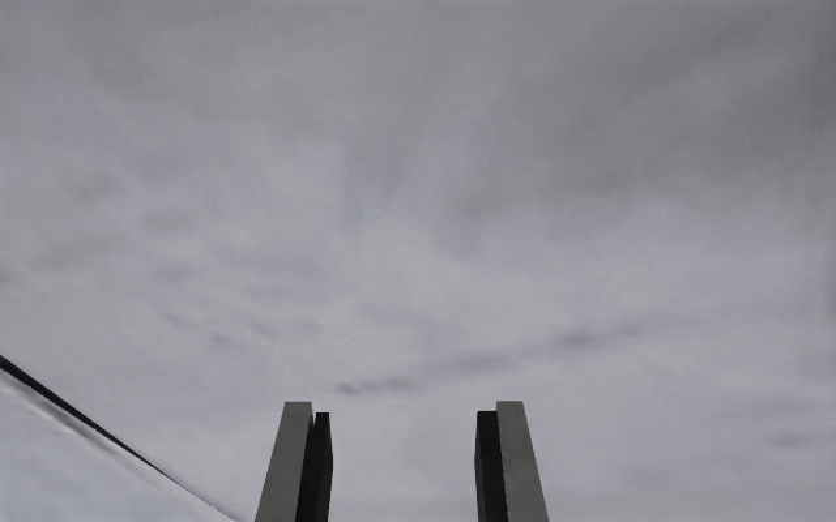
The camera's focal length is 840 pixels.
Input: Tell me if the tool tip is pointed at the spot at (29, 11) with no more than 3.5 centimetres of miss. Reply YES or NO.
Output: NO.
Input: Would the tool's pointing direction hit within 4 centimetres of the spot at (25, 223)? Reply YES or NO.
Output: NO.
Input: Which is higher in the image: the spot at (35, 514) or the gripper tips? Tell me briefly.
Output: The gripper tips are higher in the image.
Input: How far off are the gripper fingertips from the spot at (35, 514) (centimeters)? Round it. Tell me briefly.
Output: Distance from the claw tips to the spot at (35, 514) is estimated at 23 centimetres.
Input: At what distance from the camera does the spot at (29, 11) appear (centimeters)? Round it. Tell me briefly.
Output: The spot at (29, 11) appears at a camera distance of 13 centimetres.
